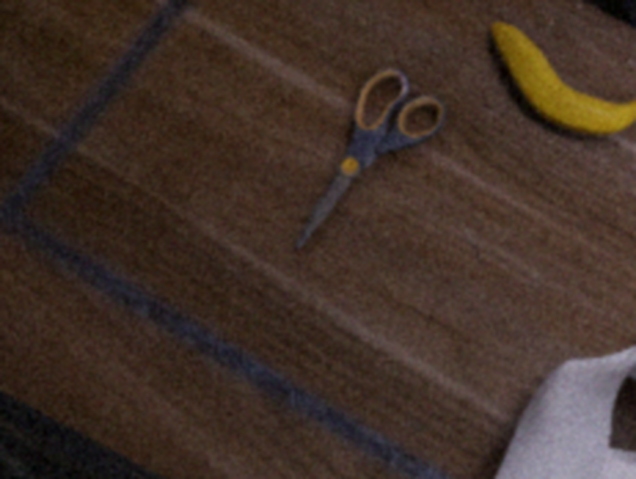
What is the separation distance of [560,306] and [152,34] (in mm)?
470

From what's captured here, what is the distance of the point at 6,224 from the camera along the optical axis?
1250 millimetres

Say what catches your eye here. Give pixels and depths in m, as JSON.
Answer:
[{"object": "yellow toy banana", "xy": [568, 114], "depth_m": 1.223}]

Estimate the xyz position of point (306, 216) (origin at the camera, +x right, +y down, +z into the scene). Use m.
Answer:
(-0.010, -0.021, 1.234)

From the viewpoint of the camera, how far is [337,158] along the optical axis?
1254mm

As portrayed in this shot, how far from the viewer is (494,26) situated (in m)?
1.281

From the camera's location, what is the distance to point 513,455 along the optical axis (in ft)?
3.566

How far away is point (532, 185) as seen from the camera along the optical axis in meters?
1.230

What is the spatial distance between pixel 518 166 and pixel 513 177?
0.012 metres

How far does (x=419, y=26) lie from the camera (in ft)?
4.270

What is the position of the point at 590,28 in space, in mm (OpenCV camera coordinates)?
(260, -201, 1288)

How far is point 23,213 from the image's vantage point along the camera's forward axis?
1.254 metres

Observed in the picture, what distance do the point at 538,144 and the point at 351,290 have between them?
0.731 ft

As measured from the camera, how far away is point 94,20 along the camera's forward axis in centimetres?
132.7

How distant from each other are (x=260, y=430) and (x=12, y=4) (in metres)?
0.497
